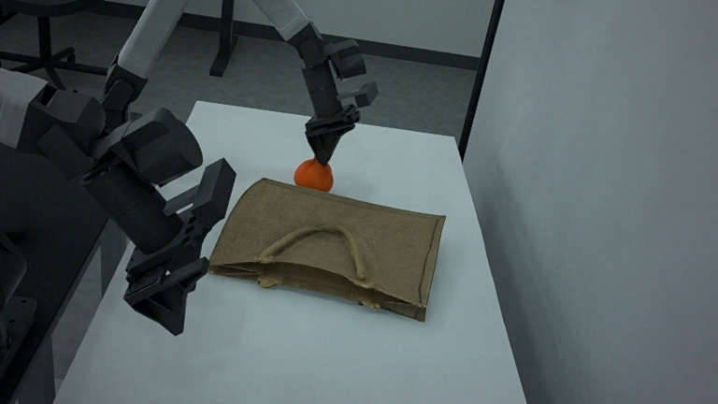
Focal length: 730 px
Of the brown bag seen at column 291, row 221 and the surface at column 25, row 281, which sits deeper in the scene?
The brown bag seen at column 291, row 221

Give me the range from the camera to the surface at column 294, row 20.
~1.34 m

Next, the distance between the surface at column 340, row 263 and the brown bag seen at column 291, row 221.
~0.16 m

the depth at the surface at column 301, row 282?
~1.25 m

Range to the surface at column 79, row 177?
~1.32 m

